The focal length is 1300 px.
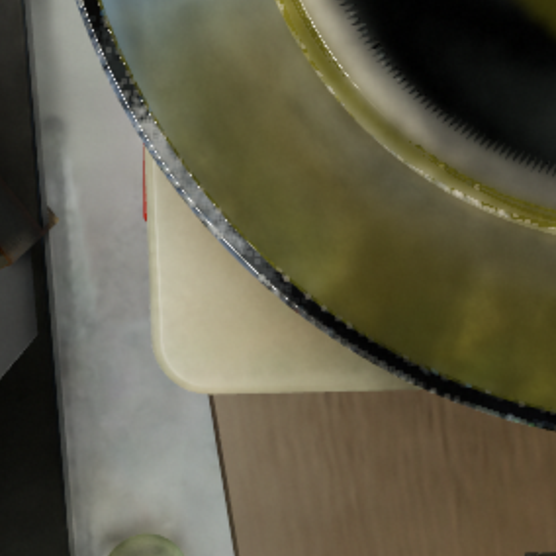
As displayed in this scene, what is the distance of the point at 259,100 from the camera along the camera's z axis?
0.15 m

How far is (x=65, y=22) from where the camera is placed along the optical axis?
95.6 cm

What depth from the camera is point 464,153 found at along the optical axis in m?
0.16

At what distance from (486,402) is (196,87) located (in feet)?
0.15

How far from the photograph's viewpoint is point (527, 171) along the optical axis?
6.23 inches

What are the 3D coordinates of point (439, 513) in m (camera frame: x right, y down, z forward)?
(0.035, 0.051, 0.288)

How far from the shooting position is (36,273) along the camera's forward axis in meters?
0.94

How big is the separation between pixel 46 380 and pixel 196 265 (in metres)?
0.81

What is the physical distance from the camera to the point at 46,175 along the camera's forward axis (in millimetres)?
981

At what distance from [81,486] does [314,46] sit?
910 millimetres

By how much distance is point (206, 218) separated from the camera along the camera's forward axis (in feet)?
0.45

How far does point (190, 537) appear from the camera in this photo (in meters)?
1.04

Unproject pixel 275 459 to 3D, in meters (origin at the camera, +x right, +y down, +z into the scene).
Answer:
(0.000, 0.039, 0.287)

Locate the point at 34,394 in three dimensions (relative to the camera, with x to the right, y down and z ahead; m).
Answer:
(-0.172, 0.081, 0.963)

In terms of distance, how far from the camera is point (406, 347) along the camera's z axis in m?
0.14

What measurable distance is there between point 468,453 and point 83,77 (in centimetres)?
72.7
